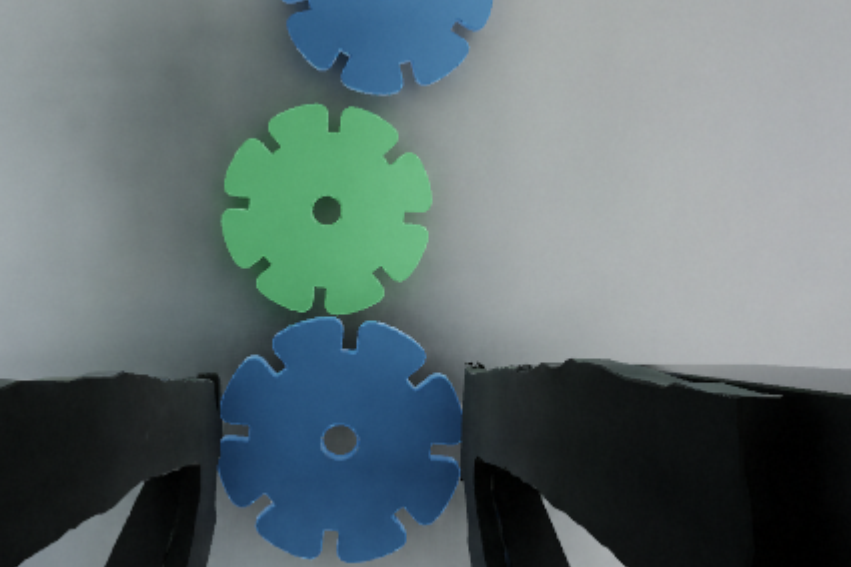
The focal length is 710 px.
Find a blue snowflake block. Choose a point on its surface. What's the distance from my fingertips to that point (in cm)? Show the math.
Where the fingertips would meet: at (340, 421), depth ≈ 9.4 cm
Blue snowflake block: at (327, 497), depth ≈ 9.4 cm
Ahead = object depth − fingertip depth = 9.4 − 9.4 = 0.0 cm
Right of the fingertips ≈ -0.2 cm
Down from the fingertips ≈ 1.0 cm
Total distance = √(ahead² + right² + down²) = √(0.0² + (-0.2)² + 1.0²) = 1.0 cm
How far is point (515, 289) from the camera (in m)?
0.115
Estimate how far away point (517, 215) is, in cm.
11.4
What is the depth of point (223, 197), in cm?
11.3
